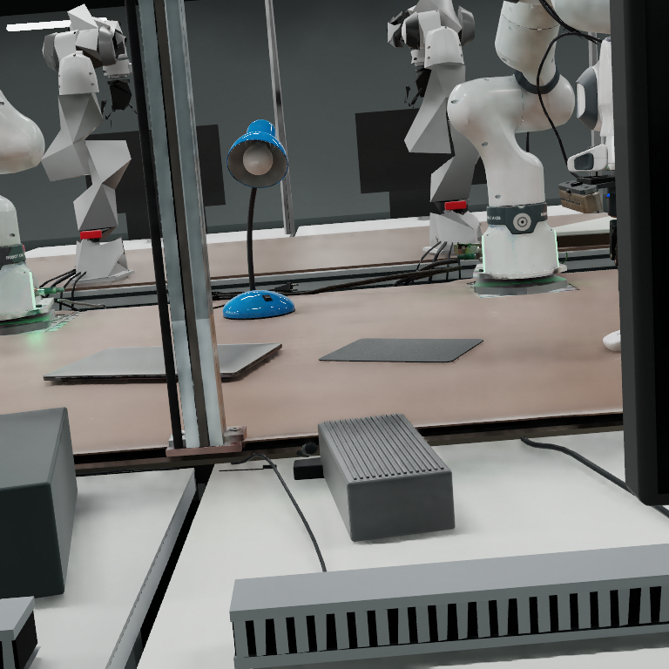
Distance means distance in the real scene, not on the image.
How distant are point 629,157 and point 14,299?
68.71 inches

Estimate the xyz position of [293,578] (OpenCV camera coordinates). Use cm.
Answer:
(-2.7, 16.1, 68.8)

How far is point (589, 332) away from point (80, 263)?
178.1cm

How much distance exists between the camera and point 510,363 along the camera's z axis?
1.42 metres

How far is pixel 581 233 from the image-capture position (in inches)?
114.56

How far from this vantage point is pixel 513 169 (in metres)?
2.01

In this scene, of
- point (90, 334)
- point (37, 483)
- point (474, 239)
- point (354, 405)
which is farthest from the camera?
point (474, 239)

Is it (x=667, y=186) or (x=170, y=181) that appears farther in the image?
(x=170, y=181)

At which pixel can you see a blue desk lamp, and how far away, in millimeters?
(260, 166), 1857 millimeters

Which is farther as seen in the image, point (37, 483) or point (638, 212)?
point (37, 483)

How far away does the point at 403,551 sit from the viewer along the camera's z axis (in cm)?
82.9

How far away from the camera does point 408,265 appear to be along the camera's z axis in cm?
286.8

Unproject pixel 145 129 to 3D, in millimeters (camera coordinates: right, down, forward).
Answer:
(-191, -206, 1051)

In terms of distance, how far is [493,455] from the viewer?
3.486 feet

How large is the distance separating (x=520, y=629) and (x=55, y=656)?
1.009ft

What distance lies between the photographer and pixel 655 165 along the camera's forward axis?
48.2cm

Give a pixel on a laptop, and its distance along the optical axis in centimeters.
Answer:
[151, 368], 150.2 centimeters

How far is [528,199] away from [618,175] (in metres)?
1.55

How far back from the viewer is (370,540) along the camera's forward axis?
0.86m
